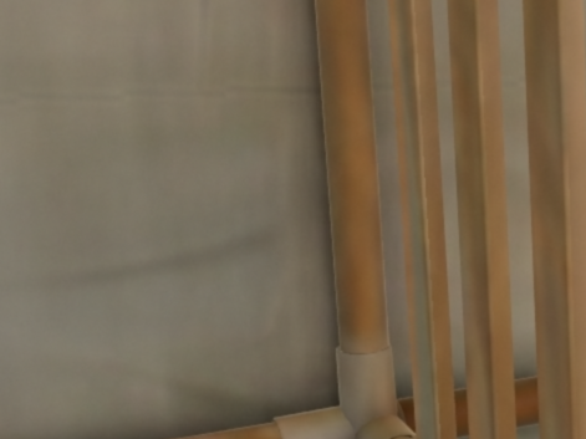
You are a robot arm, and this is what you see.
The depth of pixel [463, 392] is 575 millimetres.
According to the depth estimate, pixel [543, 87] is 388 millimetres from the camera.
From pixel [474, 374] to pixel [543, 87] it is 106 millimetres.
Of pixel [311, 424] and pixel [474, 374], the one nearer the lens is pixel [474, 374].
